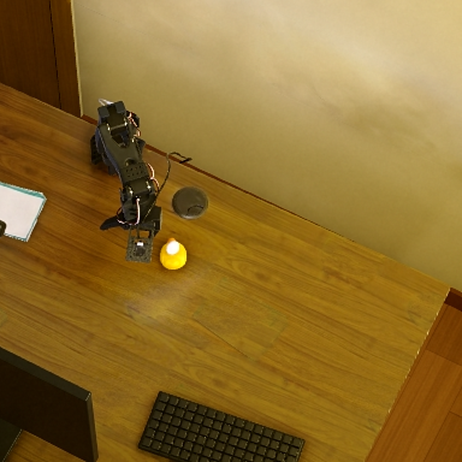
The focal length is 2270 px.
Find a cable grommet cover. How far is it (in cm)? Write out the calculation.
Position in the image: (181, 208)
Edges: (172, 203), (208, 203)
Apparent size = 208 - 172 = 36 px
True size ≈ 7.0 cm
Depth = focal length · true size / apparent size = 2270 · 7.0 / 36 = 441.4 cm
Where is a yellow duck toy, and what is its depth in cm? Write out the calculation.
Position in the image: (169, 250)
Edges: (163, 246), (182, 265)
Apparent size = √((182 - 163)² + (265 - 246)²) = 27 px
True size ≈ 5.3 cm
Depth = focal length · true size / apparent size = 2270 · 5.3 / 27 = 445.6 cm
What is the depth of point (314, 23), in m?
4.722
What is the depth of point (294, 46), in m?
4.849
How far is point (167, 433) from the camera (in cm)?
421.3
